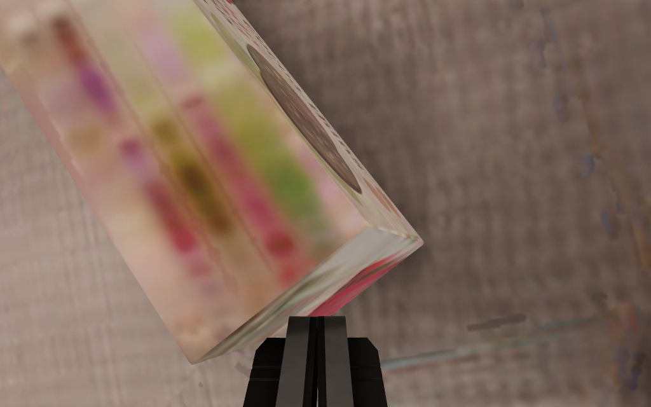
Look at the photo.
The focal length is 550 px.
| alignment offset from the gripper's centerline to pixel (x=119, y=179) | left by 4.6 centimeters, up by 4.2 centimeters |
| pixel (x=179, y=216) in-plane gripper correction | left by 3.1 centimeters, up by 3.5 centimeters |
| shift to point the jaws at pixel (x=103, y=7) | left by 5.2 centimeters, up by 7.9 centimeters |
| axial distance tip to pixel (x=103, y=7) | 3.5 centimeters |
